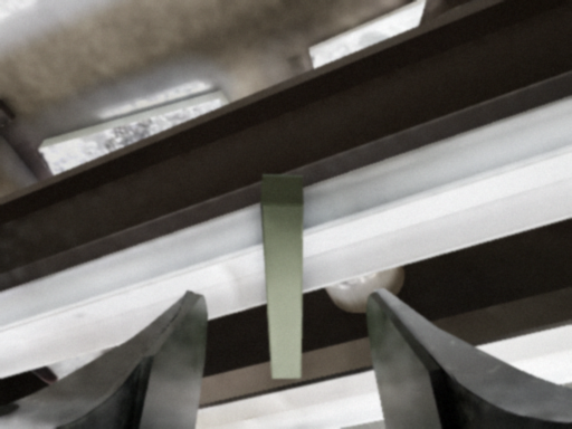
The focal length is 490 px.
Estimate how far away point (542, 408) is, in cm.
6.2
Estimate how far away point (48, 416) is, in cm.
6.7
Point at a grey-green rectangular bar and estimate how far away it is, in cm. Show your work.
Location: (284, 321)
Edge pixels: (265, 276), (302, 276)
Size in pixels = 302 − 265 = 37 px
Physical size ≈ 1.2 cm
Depth = focal length × physical size / size in pixels = 490 × 1.2 / 37 = 15.9 cm
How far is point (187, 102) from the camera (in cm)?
34.5
